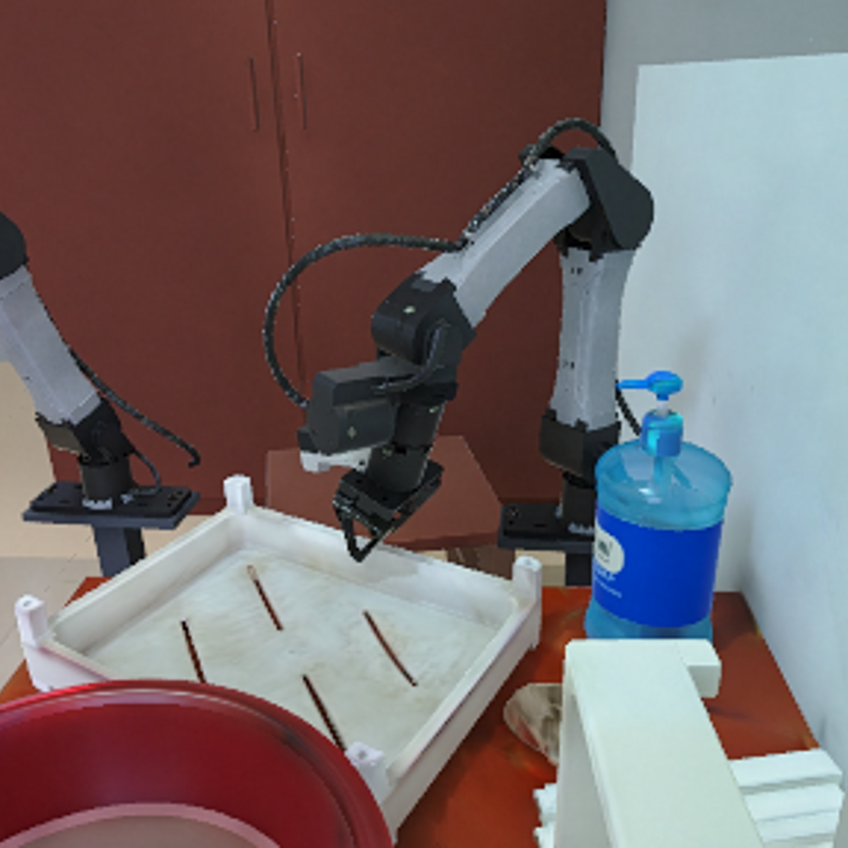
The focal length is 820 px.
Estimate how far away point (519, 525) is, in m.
0.99
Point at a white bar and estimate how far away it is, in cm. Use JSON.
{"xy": [787, 769], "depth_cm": 62.2}
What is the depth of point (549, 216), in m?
0.77
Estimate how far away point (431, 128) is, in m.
1.65
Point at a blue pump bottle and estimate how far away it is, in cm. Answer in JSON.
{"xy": [646, 563], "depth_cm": 71.1}
